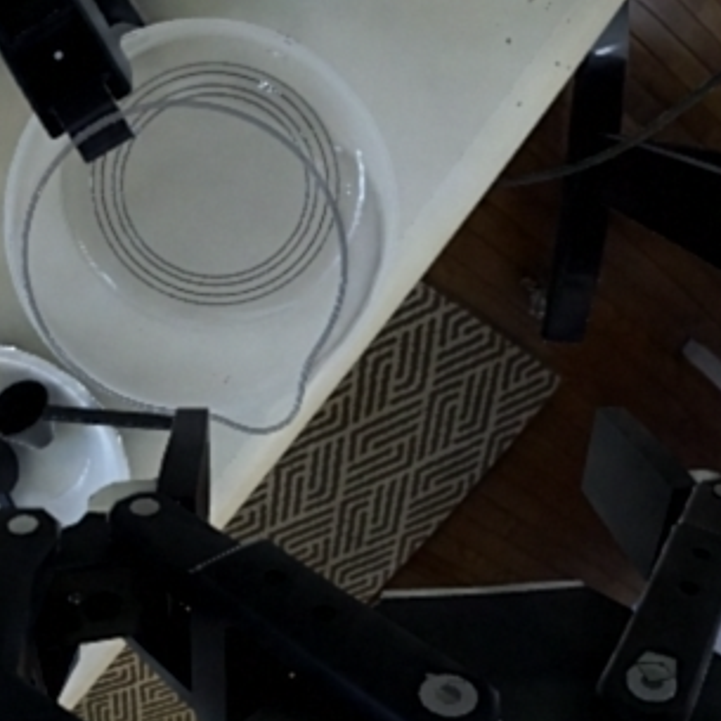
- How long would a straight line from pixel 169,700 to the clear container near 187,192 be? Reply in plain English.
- The actual distance between pixel 169,700 and the clear container near 187,192 is close to 65.5in.
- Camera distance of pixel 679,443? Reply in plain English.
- The range from the camera to pixel 679,443 is 60.3in.
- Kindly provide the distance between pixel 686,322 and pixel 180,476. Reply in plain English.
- A straight line from pixel 686,322 to pixel 180,476 would be 57.7in long.
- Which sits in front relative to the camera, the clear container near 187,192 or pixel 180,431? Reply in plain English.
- Between the clear container near 187,192 and pixel 180,431, the one that comes first in depth is pixel 180,431.
